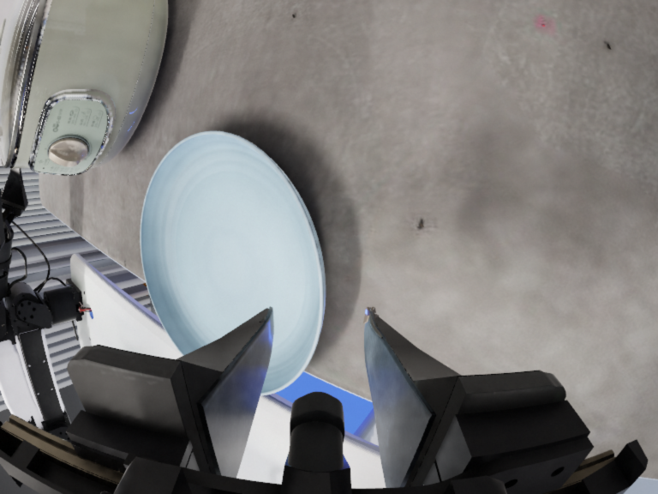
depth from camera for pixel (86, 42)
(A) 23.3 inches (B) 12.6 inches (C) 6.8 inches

(C)

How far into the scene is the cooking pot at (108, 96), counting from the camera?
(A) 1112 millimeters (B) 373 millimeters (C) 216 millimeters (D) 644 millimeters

(C)

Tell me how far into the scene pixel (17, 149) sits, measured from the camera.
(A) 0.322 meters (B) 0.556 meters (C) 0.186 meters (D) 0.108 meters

(C)

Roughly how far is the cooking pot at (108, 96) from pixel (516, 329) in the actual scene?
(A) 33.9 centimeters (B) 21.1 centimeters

(A)

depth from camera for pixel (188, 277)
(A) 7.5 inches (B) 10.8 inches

(B)

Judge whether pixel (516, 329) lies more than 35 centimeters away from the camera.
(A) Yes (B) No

(B)

